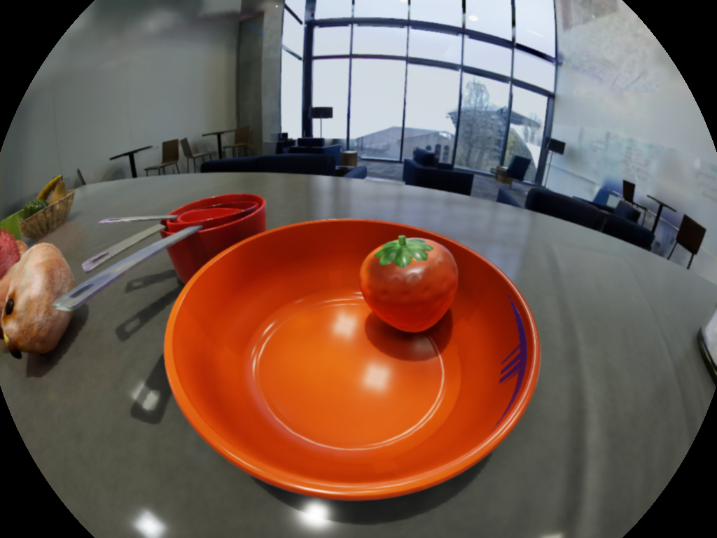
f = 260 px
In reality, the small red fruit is 0.042 m wide.
